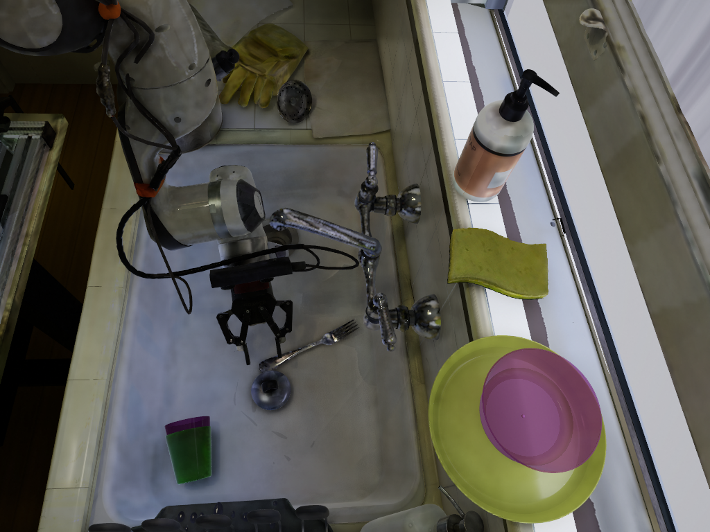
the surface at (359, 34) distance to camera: 118.9 centimetres
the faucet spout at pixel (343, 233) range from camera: 72.5 centimetres
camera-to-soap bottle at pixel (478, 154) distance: 58.6 centimetres
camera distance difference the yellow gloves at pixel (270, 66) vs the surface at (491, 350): 49.5 centimetres
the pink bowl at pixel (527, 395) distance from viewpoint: 53.9 centimetres
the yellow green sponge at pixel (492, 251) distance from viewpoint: 59.9 centimetres
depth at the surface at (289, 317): 91.6 centimetres
